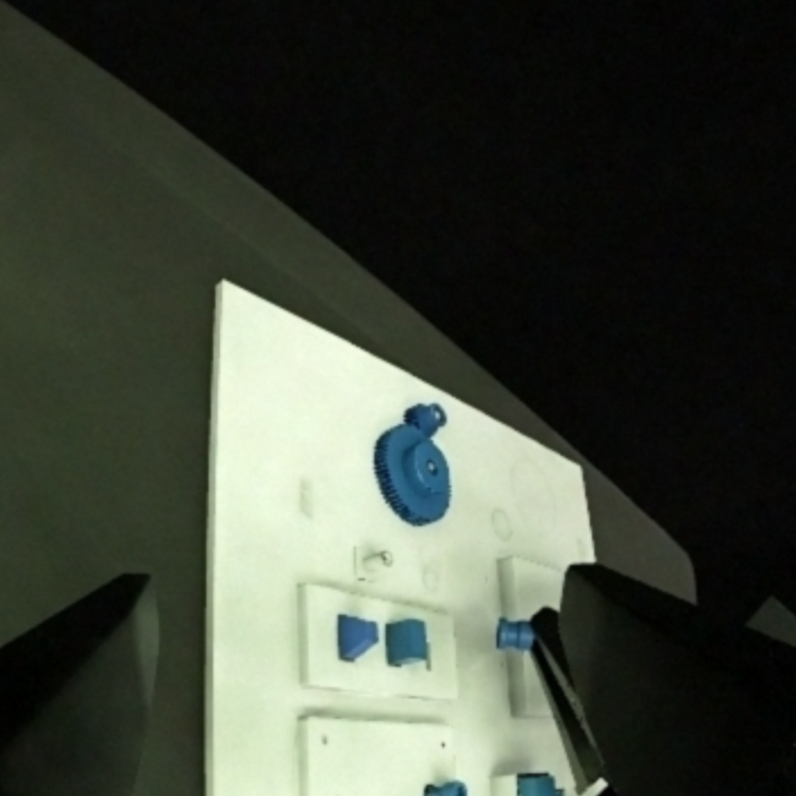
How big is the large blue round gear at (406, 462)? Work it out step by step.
True span: about 6.2 cm
Edges: (390, 429), (436, 521)
Apparent span = sqrt((436 - 390)^2 + (521 - 429)^2) = 103 px
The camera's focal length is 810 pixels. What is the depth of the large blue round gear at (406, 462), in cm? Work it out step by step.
Depth = focal length * true span / apparent span = 810 * 6.2 / 103 = 48.8 cm
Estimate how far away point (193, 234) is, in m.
0.43
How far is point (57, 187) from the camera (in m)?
0.38
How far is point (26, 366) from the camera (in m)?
0.33
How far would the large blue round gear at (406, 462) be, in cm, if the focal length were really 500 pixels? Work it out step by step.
Depth = focal length * true span / apparent span = 500 * 6.2 / 103 = 30.1 cm
